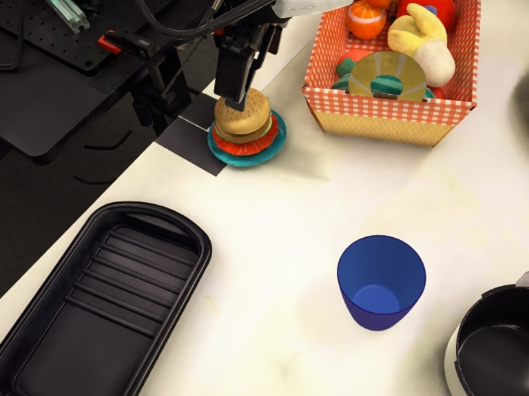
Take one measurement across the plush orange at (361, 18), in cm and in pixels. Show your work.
Actual size ≈ 5.3 cm
Endpoints: (347, 12), (382, 28)
Size in the image = √((382 − 347)² + (28 − 12)²) = 38 px
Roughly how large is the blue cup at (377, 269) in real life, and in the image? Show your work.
Actual size ≈ 8.0 cm
Endpoints: (361, 237), (402, 318)
Size in the image = √((402 − 361)² + (318 − 237)²) = 91 px
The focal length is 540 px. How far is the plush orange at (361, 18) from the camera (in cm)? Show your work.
Depth = focal length × actual size ÷ size in the image = 540 × 5.3 ÷ 38 = 75.3 cm
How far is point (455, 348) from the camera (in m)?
0.429
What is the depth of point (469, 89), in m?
0.567
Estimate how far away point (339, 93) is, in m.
0.578
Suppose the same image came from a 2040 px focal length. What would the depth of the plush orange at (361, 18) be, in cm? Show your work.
Depth = focal length × actual size ÷ size in the image = 2040 × 5.3 ÷ 38 = 284.5 cm
